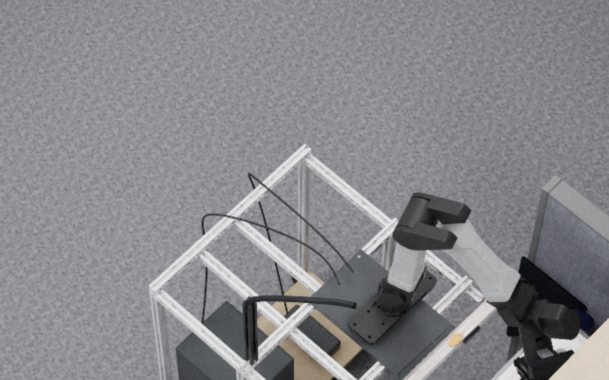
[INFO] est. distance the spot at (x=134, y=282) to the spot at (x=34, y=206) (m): 0.32
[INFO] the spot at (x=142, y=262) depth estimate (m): 5.23
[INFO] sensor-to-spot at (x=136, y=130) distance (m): 5.41
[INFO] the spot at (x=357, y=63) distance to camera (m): 5.51
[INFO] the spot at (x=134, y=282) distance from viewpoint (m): 5.21
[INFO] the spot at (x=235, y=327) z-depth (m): 4.76
